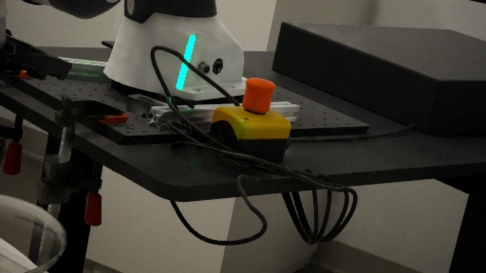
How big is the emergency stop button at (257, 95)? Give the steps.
Physical size ≈ 4.4 cm
Edge pixels: (255, 111), (261, 78)
Apparent size = √((261 - 255)² + (111 - 78)²) = 34 px
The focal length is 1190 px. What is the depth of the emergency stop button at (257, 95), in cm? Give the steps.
Distance = focal length · physical size / apparent size = 1190 · 4.4 / 34 = 154.0 cm
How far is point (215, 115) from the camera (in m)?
1.517
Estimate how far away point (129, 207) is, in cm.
319.1
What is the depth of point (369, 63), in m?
1.921
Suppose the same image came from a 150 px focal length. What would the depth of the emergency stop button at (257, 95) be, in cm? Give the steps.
Distance = focal length · physical size / apparent size = 150 · 4.4 / 34 = 19.4 cm
